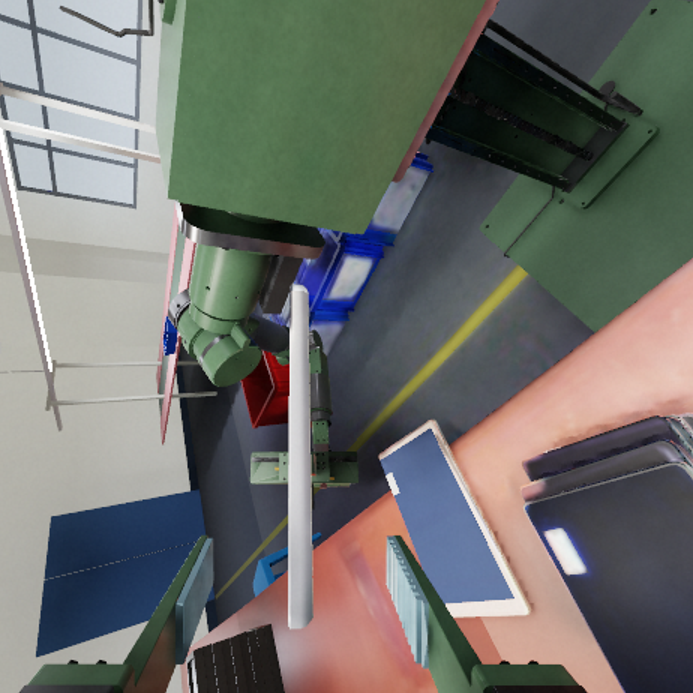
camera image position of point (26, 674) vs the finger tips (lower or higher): Lower
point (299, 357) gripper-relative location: Left 1 millimetre; up 100 millimetres; forward 29 millimetres
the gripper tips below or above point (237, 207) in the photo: Below
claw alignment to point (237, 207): Left 55 millimetres; up 230 millimetres
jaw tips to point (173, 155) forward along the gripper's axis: 93 millimetres
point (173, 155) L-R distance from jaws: Left 96 millimetres
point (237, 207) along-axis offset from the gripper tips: 139 millimetres
